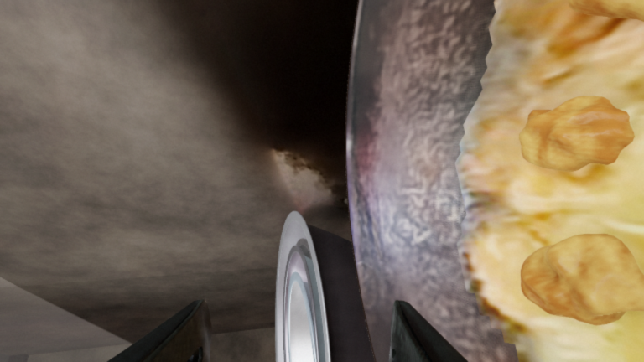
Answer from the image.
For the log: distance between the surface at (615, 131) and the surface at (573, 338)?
144 millimetres
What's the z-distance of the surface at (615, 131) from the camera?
181 millimetres
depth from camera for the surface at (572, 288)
193 millimetres
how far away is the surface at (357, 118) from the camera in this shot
370 millimetres
